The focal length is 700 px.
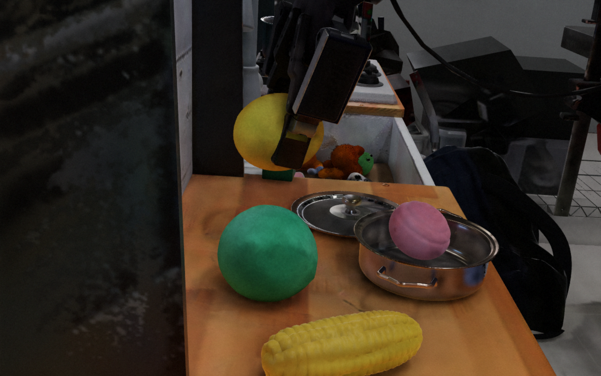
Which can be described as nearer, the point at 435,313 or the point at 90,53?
the point at 90,53

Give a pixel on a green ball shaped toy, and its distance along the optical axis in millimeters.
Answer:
(266, 236), 415 millimeters

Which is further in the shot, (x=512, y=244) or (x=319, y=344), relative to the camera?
(x=512, y=244)

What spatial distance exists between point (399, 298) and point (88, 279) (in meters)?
0.21

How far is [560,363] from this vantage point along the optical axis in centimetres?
143.5

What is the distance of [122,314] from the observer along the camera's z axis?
1.090 ft

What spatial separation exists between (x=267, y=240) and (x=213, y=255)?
0.10 metres

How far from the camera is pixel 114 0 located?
0.28 meters

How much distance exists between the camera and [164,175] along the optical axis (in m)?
0.31

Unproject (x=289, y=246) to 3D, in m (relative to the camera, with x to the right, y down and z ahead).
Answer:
(-0.007, 0.035, 0.415)

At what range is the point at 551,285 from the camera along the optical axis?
1.52m

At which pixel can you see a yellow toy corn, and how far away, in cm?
(342, 350), 35.1 cm

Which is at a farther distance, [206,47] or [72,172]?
[206,47]

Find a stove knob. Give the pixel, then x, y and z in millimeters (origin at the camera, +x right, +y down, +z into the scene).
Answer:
(368,75), at (102, -168, 1045)

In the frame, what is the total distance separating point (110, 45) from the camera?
28.8 centimetres

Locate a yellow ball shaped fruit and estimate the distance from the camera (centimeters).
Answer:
[267, 112], 48.8 centimeters

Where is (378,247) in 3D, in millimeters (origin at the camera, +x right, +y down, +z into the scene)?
(59, 45, 526)

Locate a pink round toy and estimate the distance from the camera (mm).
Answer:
(410,228), 470 mm

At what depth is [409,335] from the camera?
1.218 feet

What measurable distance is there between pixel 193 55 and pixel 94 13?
0.35 meters

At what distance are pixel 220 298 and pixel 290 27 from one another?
19.7cm

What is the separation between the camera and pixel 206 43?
2.042ft
